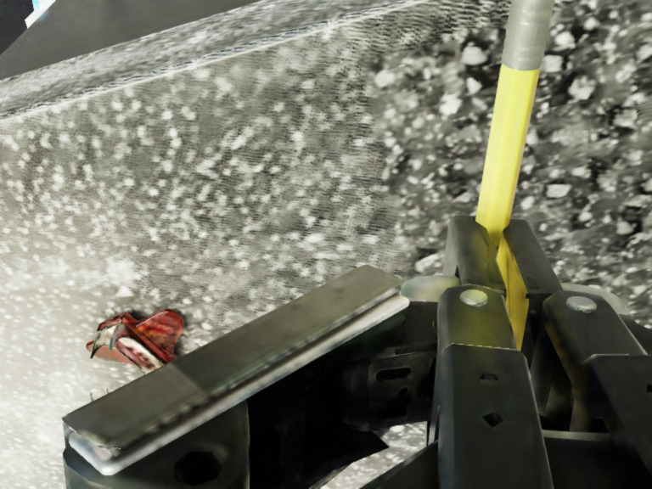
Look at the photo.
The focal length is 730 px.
**Estimate the camera's range to the pencil at <503, 138>. (in cm)**
14.7

**Camera distance of the dark red staple remover at <139, 336>? (in cm)**
25.2

**The point at <463, 292> is how far from the camera? (in cm)**
12.8

**Estimate the distance that separates the pencil at <503, 138> and the dark red staple remover at <139, 336>. (in cm)**
15.4

**i need the depth for the point at <220, 381>
(in cm)**
9.5

